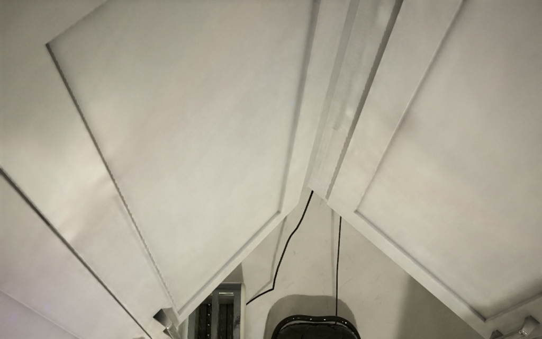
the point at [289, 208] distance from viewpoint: 1.136 metres
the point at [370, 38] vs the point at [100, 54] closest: The point at [100, 54]
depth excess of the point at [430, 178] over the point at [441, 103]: 0.137 metres
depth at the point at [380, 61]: 0.732 metres
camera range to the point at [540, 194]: 0.701 metres
